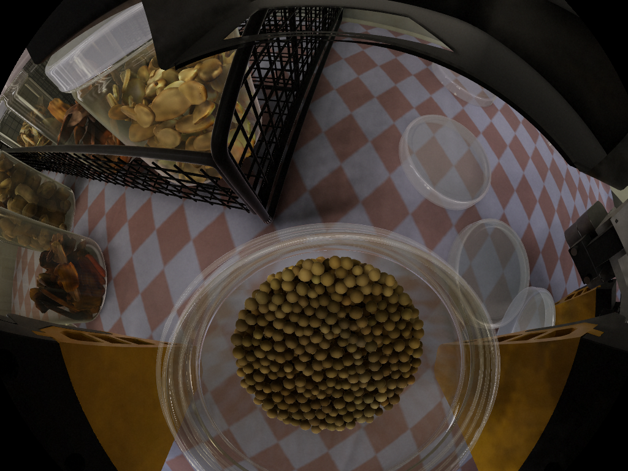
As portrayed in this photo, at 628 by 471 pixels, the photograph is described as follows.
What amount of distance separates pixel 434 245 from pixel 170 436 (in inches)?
7.17

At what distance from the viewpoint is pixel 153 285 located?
151mm

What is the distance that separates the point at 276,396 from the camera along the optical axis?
81 millimetres

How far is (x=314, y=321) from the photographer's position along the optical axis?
0.085 metres

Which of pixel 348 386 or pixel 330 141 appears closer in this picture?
pixel 348 386

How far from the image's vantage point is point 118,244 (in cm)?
15.9

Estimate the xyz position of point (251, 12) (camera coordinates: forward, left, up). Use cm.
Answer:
(1.7, 0.7, 2.4)

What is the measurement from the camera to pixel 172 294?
150 mm

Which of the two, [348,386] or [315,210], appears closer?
[348,386]

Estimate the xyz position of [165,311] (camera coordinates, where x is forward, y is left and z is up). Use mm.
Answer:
(147, 111, -57)

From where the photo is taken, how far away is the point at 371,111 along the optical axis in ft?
0.597

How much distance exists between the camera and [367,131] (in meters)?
0.177

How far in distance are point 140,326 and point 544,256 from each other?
0.366 meters

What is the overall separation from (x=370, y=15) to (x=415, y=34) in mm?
65

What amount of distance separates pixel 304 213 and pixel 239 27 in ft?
0.941

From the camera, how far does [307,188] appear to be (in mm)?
166
